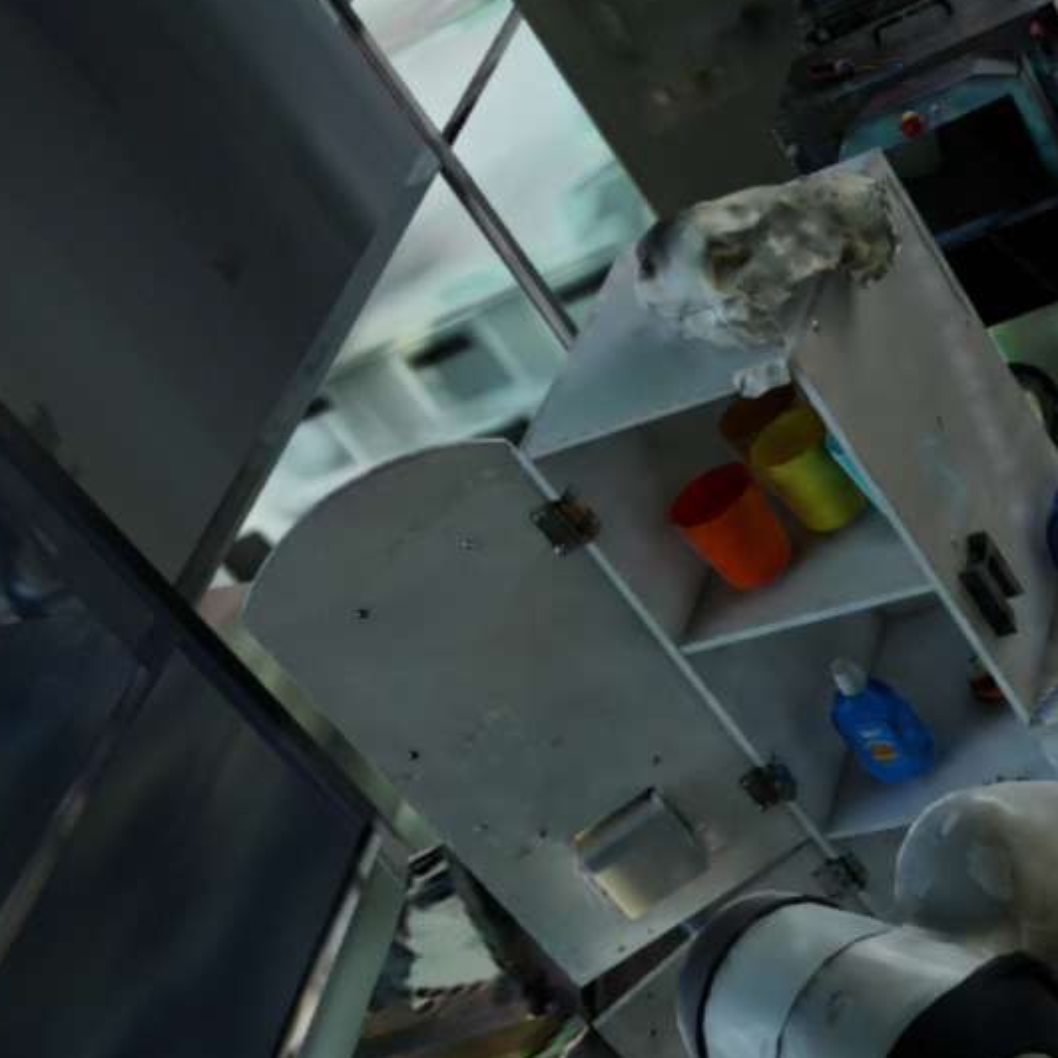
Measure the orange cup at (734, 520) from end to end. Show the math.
Real size ≈ 10.5 cm
Opposite edges: (695, 479), (780, 570)
Size in the image = sqrt((780 - 695)^2 + (570 - 479)^2) = 125 px
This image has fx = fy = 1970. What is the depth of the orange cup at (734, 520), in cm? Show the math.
Depth = focal length * real size / size in the image = 1970 * 10.5 / 125 = 165.5 cm
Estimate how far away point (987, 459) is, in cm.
160.7
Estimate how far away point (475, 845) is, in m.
1.65
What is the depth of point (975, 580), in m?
1.51
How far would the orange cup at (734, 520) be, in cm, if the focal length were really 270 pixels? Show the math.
Depth = focal length * real size / size in the image = 270 * 10.5 / 125 = 22.7 cm
